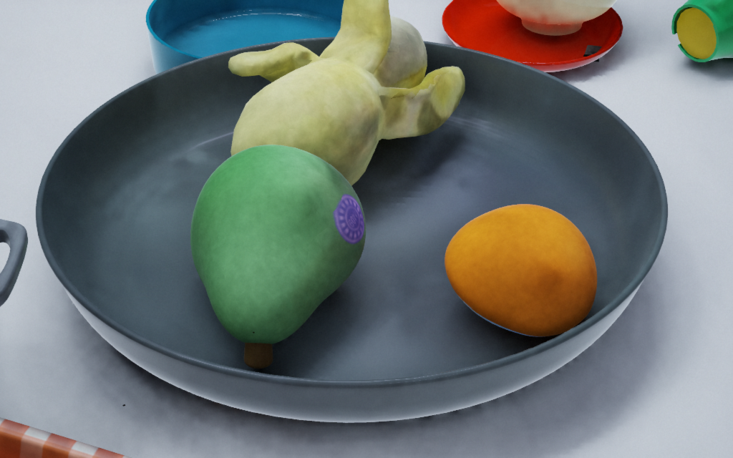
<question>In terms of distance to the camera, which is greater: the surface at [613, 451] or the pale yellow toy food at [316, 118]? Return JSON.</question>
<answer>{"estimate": "pale yellow toy food at [316, 118]"}</answer>
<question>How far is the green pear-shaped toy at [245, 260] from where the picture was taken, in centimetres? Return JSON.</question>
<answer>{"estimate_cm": 49.2}</answer>
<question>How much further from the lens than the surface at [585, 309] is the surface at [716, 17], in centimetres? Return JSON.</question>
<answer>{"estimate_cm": 17.7}</answer>
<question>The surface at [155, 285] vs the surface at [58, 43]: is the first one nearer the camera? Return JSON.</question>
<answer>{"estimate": true}</answer>
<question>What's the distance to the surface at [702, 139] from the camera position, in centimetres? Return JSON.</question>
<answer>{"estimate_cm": 65.4}</answer>
